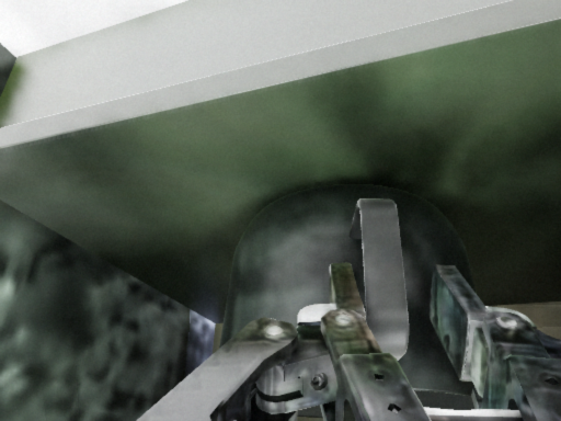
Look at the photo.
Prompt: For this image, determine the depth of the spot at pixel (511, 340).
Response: Depth: 4.4 inches.

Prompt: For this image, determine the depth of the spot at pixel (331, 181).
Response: Depth: 8.2 inches.

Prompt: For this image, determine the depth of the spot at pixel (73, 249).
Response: Depth: 10.9 inches.

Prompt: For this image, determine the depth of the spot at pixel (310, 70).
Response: Depth: 6.0 inches.

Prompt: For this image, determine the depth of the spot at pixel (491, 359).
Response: Depth: 4.4 inches.

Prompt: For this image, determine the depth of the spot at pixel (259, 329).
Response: Depth: 4.6 inches.

